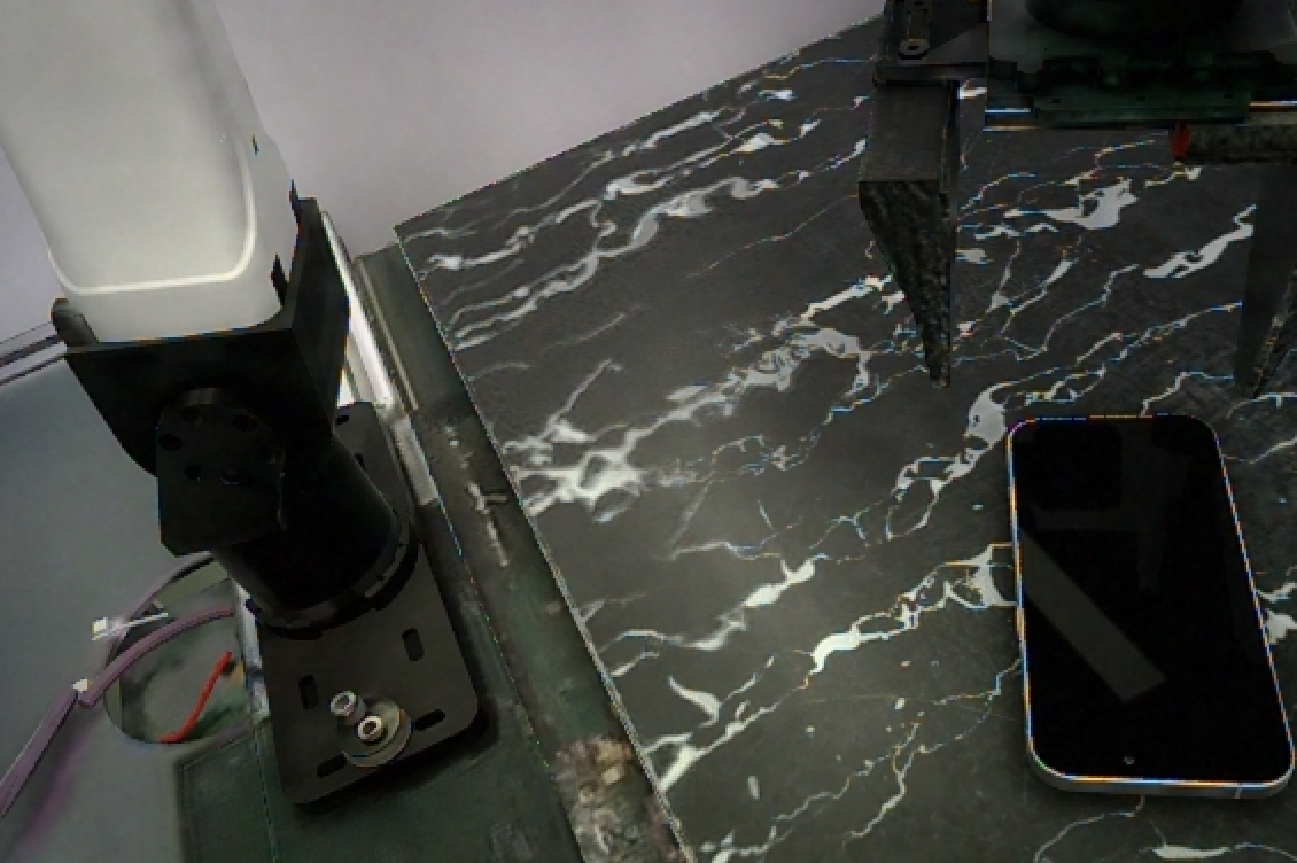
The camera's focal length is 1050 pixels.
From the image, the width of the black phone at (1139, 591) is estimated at 7.2 cm.
